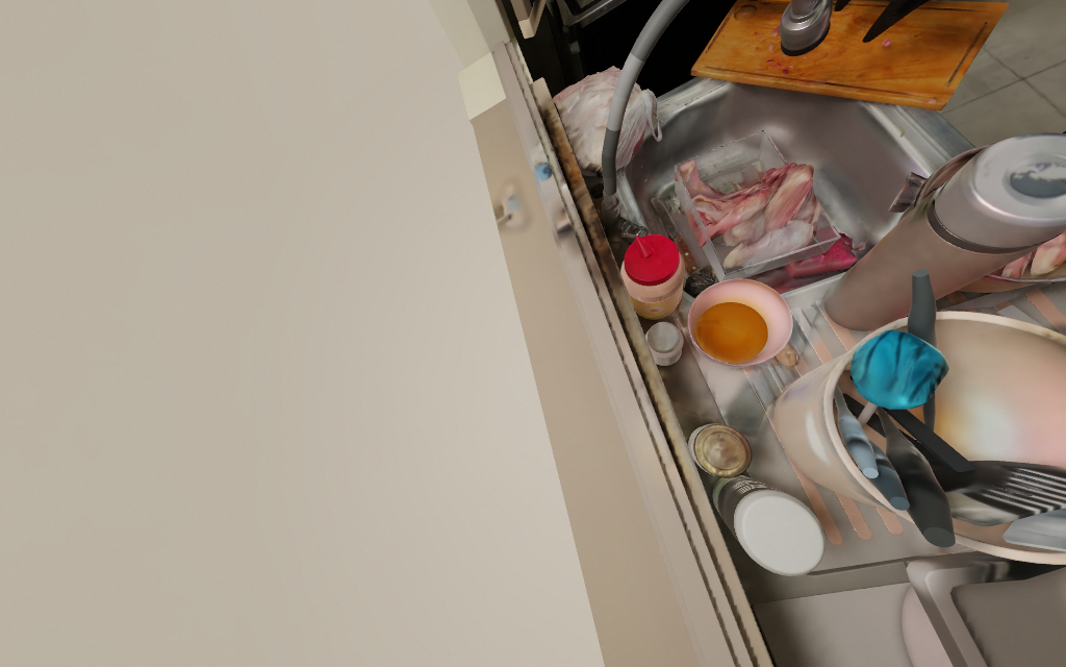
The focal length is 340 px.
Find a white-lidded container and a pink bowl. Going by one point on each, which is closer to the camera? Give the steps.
White-lidded container: at (793, 547), depth ≈ 27.4 cm
Pink bowl: at (766, 323), depth ≈ 48.5 cm
Compare the depths: 27.4 < 48.5
Closer: white-lidded container
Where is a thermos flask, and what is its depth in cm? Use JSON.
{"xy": [888, 279], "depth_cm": 34.5}
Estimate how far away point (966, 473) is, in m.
0.278
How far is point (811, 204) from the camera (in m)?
0.553
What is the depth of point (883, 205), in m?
0.552
